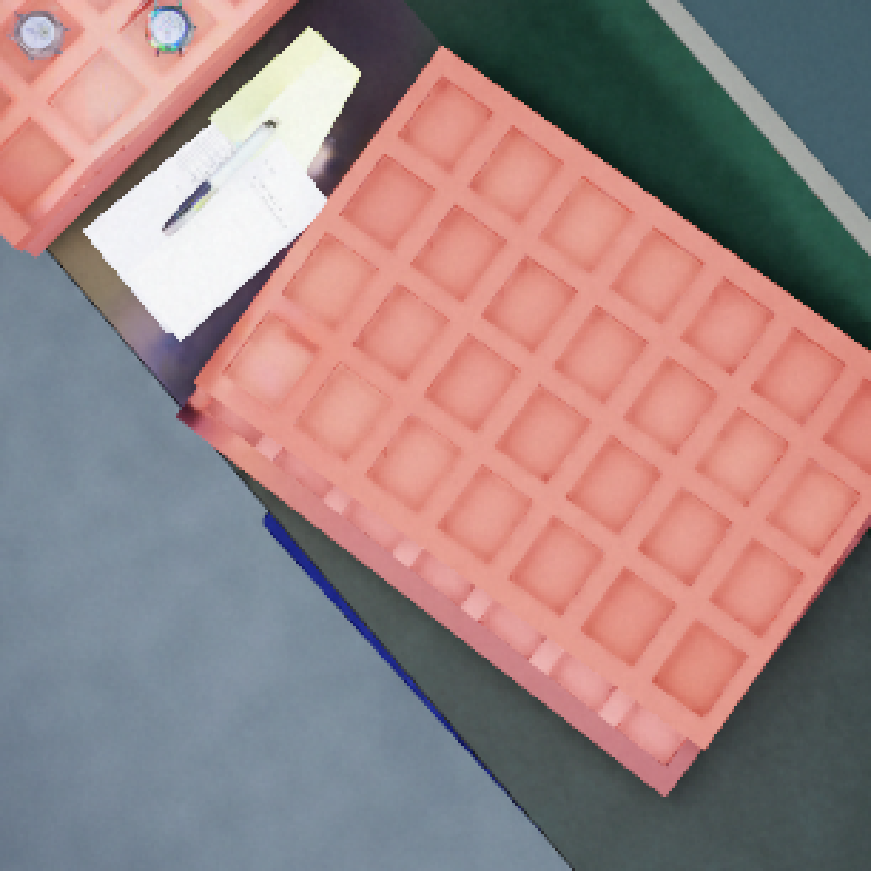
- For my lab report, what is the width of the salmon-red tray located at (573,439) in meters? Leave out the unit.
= 0.37
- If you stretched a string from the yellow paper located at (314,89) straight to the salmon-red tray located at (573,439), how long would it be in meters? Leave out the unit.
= 0.40
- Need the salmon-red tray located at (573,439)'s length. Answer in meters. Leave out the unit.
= 0.54
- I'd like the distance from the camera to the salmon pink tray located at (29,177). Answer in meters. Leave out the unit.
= 1.73
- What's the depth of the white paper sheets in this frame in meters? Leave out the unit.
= 1.80
